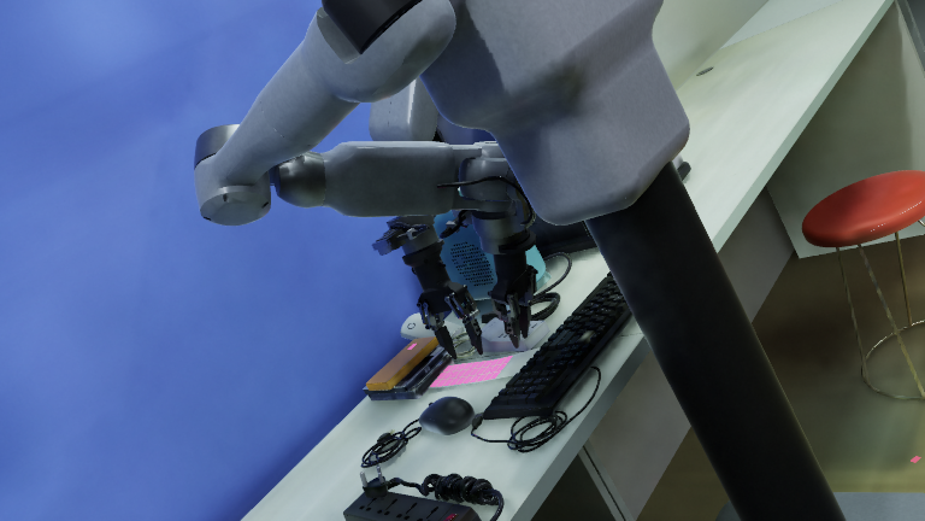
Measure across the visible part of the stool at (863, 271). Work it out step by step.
True size ≈ 50.4 cm
Endpoints: (863, 179), (863, 379)
Size in pixels = 379 - 179 = 200 px
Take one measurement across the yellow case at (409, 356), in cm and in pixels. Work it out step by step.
True size ≈ 14.6 cm
Endpoints: (373, 390), (432, 336)
Size in pixels = √((432 - 373)² + (390 - 336)²) = 80 px
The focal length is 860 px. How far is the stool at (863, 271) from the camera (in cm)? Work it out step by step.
Depth = focal length · true size / size in pixels = 860 · 50.4 / 200 = 216.7 cm
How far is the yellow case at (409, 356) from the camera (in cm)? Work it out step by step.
Depth = focal length · true size / size in pixels = 860 · 14.6 / 80 = 156.9 cm
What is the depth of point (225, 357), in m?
1.430
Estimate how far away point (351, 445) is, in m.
1.424
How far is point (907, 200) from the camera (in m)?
1.916
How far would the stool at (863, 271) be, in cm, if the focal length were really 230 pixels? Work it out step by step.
Depth = focal length · true size / size in pixels = 230 · 50.4 / 200 = 58.0 cm
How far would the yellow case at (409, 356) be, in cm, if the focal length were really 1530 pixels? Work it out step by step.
Depth = focal length · true size / size in pixels = 1530 · 14.6 / 80 = 279.2 cm
